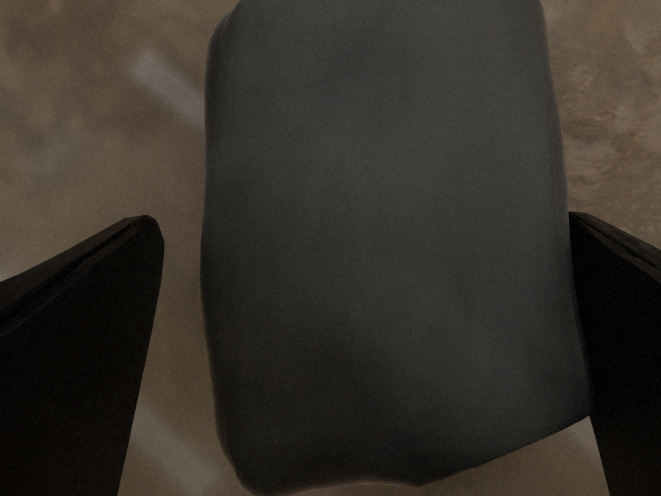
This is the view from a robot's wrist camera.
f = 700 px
- Depth estimate for the grey package at (337, 191), please. [millimeters]
- 128 mm.
- How far do you reckon point (161, 236) is from the grey package at (337, 191)? [millimeters]
- 45 mm.
- What's the depth to point (217, 433)? [millimeters]
- 129 mm.
- Estimate depth: point (161, 236). [millimeters]
- 151 mm.
- How much distance separates the camera from point (62, 130)? [millimeters]
- 275 mm.
